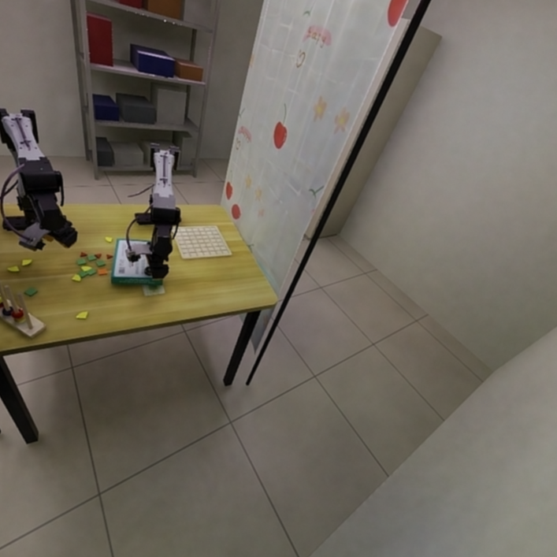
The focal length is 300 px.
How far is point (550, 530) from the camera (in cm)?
35.4
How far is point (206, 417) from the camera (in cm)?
152.3
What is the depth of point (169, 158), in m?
1.00
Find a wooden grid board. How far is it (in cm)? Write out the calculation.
Pixel: (213, 246)
Opposite edges: (176, 243), (224, 239)
Size in pixels = sqrt((224 - 176)^2 + (243 - 239)^2) = 48 px
Real size ≈ 22.3 cm
Distance from the camera = focal length * real size / size in pixels = 300 * 22.3 / 48 = 139.4 cm
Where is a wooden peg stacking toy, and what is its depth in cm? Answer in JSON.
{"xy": [31, 328], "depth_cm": 84.7}
